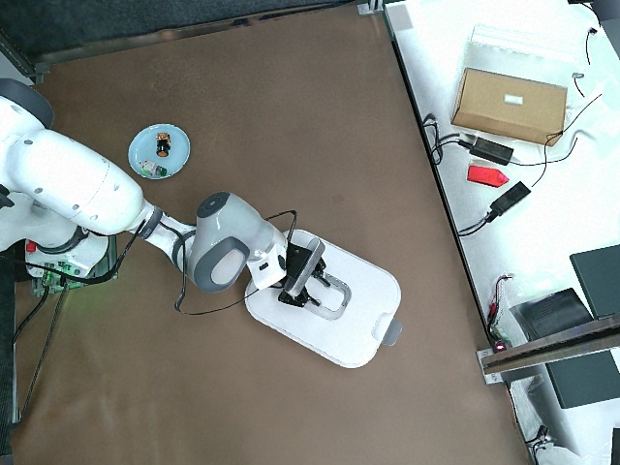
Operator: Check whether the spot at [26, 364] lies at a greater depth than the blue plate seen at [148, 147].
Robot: No.
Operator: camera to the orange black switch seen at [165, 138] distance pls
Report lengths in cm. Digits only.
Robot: 140
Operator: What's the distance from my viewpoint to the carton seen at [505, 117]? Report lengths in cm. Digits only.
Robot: 135
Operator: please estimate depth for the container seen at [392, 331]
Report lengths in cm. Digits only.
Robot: 108
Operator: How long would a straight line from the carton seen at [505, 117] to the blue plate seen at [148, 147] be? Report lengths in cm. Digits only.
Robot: 104
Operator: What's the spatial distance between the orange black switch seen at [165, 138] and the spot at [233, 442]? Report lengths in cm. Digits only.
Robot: 86
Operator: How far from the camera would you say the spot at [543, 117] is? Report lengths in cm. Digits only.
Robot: 134
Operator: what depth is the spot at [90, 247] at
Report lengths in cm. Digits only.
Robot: 124
